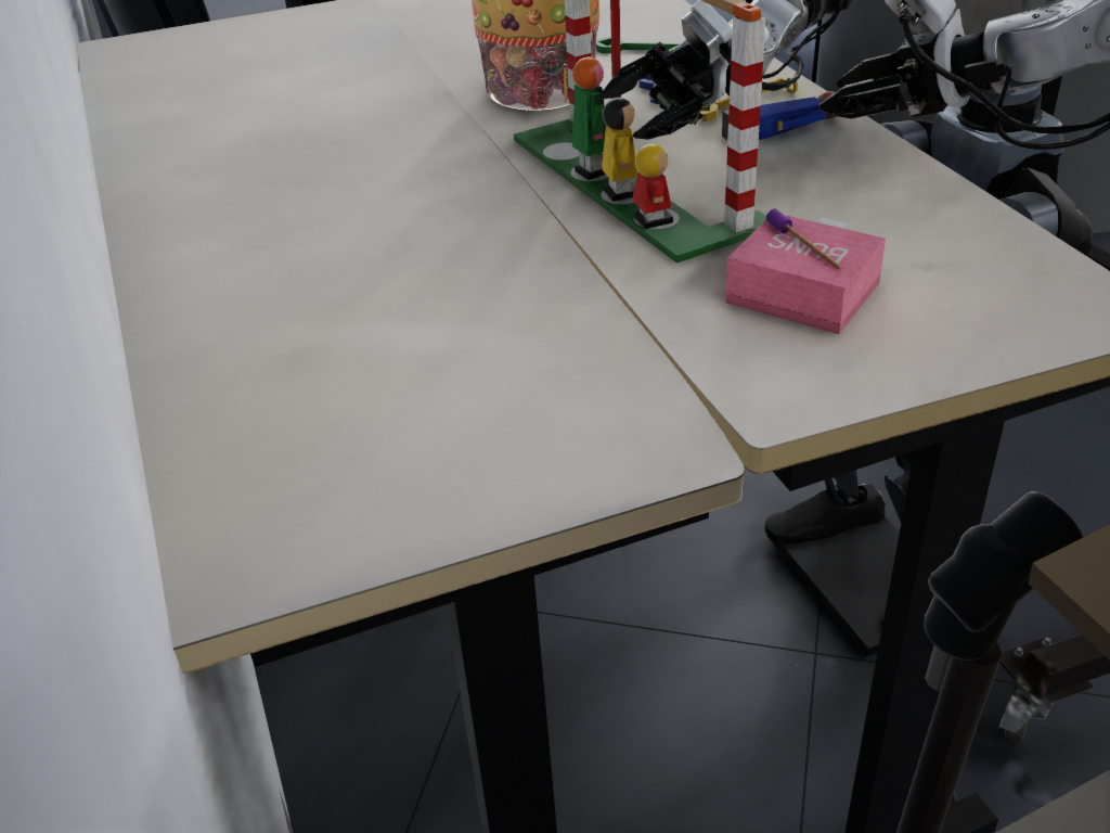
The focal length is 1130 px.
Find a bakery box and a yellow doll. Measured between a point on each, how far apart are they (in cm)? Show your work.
Bakery box: pixel (790, 283), depth ≈ 93.7 cm
Yellow doll: pixel (618, 165), depth ≈ 110.9 cm
Offset in the image plane ≈ 19.0 cm
Depth offset = 110.9 - 93.7 = 17.2 cm
Total distance = √(offset in the image plane² + depth offset²) = √(19.0² + 17.2²) = 25.6 cm
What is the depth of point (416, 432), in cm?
86.4
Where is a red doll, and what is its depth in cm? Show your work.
Position in the image: (648, 186)
Opposite edges: (648, 144), (654, 227)
Size in pixels = √((654 - 648)² + (227 - 144)²) = 83 px
Physical size ≈ 8.0 cm
Distance = focal length · physical size / size in pixels = 1130 · 8.0 / 83 = 108.9 cm
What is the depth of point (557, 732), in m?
1.605
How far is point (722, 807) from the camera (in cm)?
149.7
